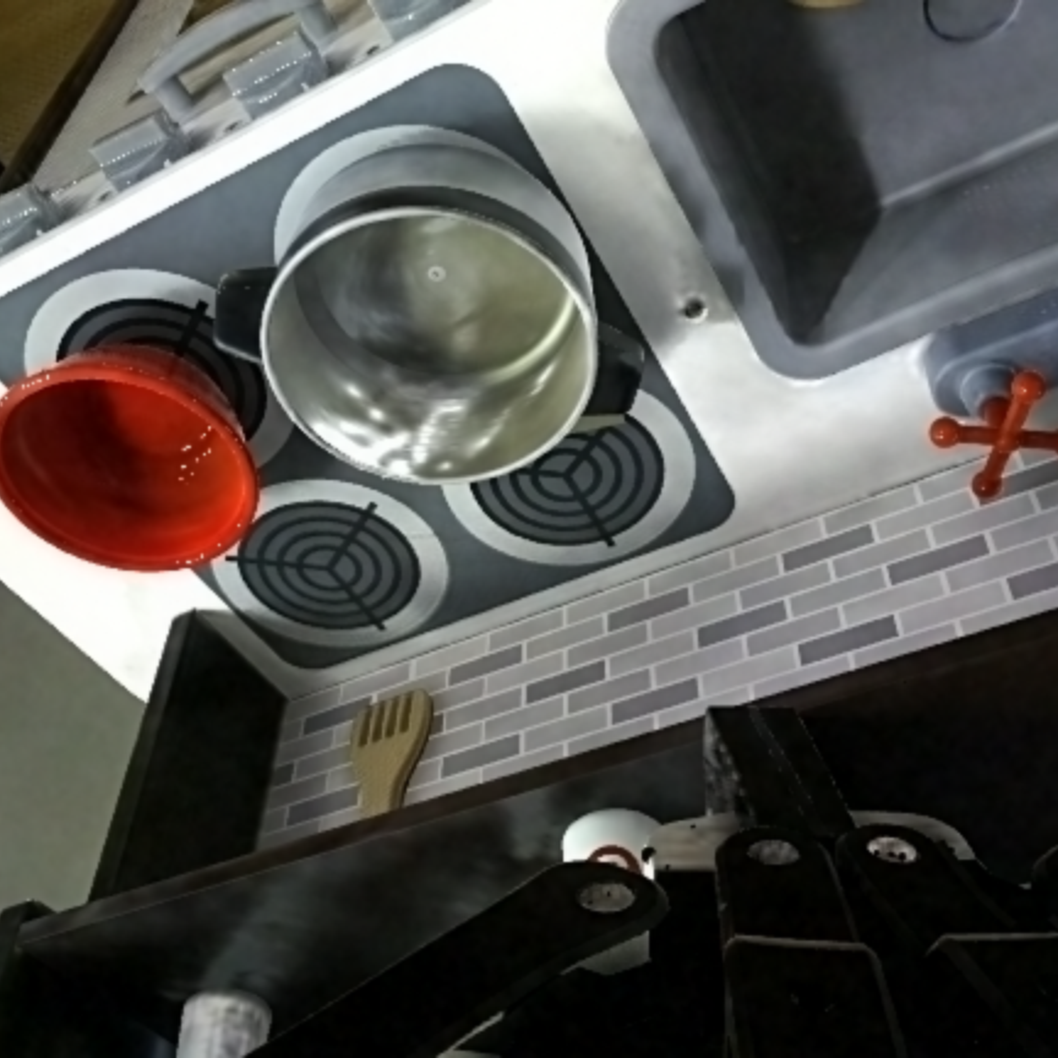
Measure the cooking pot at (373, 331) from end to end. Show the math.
Real size ≈ 13.1 cm
Endpoints: (314, 193), (548, 450)
Size in pixels = √((548 - 314)² + (450 - 193)²) = 348 px
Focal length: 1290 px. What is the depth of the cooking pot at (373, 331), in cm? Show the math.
Depth = focal length × real size / size in pixels = 1290 × 13.1 / 348 = 48.6 cm
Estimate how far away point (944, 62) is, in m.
0.531
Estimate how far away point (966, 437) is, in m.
0.499
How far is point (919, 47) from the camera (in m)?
0.527
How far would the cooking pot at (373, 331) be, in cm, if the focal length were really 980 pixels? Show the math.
Depth = focal length × real size / size in pixels = 980 × 13.1 / 348 = 36.9 cm
